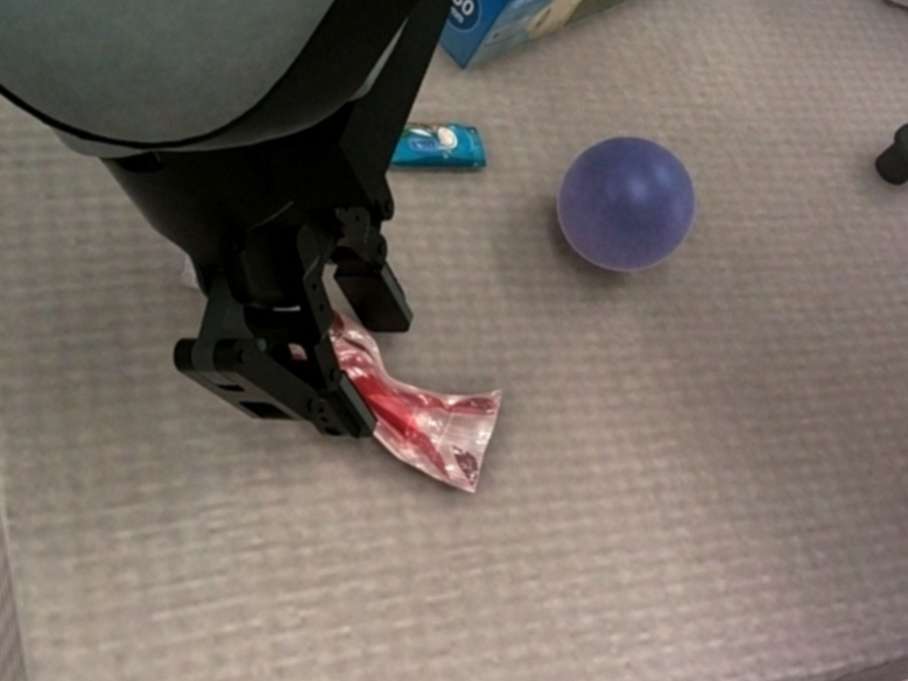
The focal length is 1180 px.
Operator: How wide does the purple ball measure?
Robot: 0.062m
Operator: Find the distance between the blue sweet located at <436, 148> and the purple ball located at <609, 219>.
Robot: 0.091m
